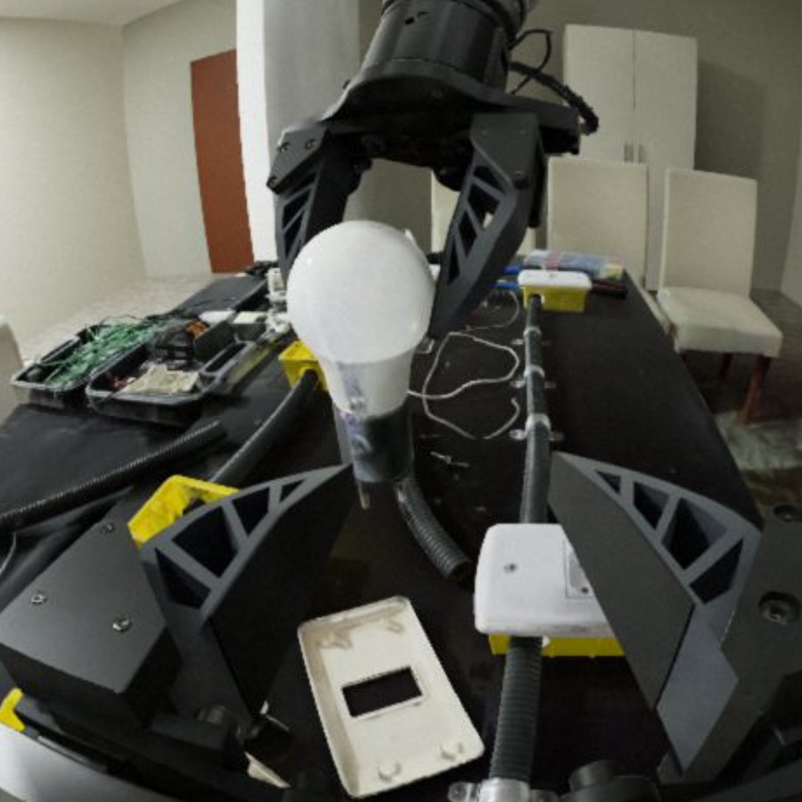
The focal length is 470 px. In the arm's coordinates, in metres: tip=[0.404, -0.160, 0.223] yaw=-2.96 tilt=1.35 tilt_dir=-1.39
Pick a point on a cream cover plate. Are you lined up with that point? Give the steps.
Cream cover plate: at (376, 750)
Where the gripper would land, going straight down: (461, 722)
Offset right in the image: about -0.044 m
Offset up in the image: about -0.017 m
Image right, in the arm's axes = (cos(yaw), sin(yaw)) = (cos(-2.96), sin(-2.96)) = (-0.984, -0.181)
Image up, in the arm's axes = (-sin(yaw), cos(yaw)) = (0.181, -0.984)
Move = offset right * image right + offset up * image up = -0.044 * (-0.984, -0.181) + (-0.017) * (0.181, -0.984) = (0.040, 0.025) m
New position = tip + move = (0.404, -0.160) + (0.040, 0.025) = (0.444, -0.135) m
Length of the move = sqrt(0.040^2 + 0.025^2) = 0.047 m
Lined up (within 0.02 m)? 0.047 >= 0.02, so no
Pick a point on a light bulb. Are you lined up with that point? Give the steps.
Light bulb: at (333, 286)
Where the gripper would land, going straight down: (461, 722)
Offset right in the image: about -0.038 m
Offset up in the image: about 0.056 m
Image right, in the arm's axes = (cos(yaw), sin(yaw)) = (cos(-2.96), sin(-2.96)) = (-0.984, -0.181)
Image up, in the arm's axes = (-sin(yaw), cos(yaw)) = (0.181, -0.984)
Move = offset right * image right + offset up * image up = -0.038 * (-0.984, -0.181) + 0.056 * (0.181, -0.984) = (0.048, -0.048) m
New position = tip + move = (0.404, -0.160) + (0.048, -0.048) = (0.452, -0.208) m
Length of the move = sqrt(0.048^2 + (-0.048)^2) = 0.068 m
Lined up (within 0.02 m)? 0.068 >= 0.02, so no
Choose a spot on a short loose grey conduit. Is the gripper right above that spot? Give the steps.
Short loose grey conduit: at (423, 529)
Where the gripper would land, going straight down: (461, 722)
Offset right in the image: about -0.021 m
Offset up in the image: about 0.137 m
Image right, in the arm's axes = (cos(yaw), sin(yaw)) = (cos(-2.96), sin(-2.96)) = (-0.984, -0.181)
Image up, in the arm's axes = (-sin(yaw), cos(yaw)) = (0.181, -0.984)
Move = offset right * image right + offset up * image up = -0.021 * (-0.984, -0.181) + 0.137 * (0.181, -0.984) = (0.045, -0.131) m
New position = tip + move = (0.404, -0.160) + (0.045, -0.131) = (0.449, -0.291) m
Length of the move = sqrt(0.045^2 + (-0.131)^2) = 0.139 m
Lined up (within 0.02 m)? 0.139 >= 0.02, so no
